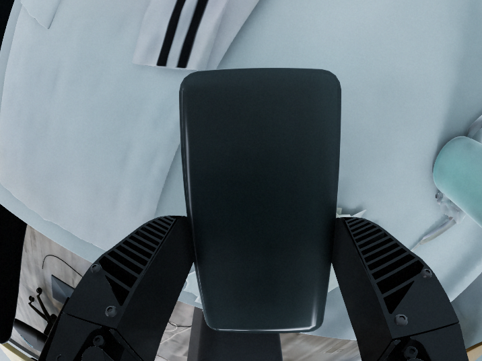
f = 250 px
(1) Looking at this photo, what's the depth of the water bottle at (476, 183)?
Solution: 19 cm.
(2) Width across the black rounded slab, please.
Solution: 6 cm.
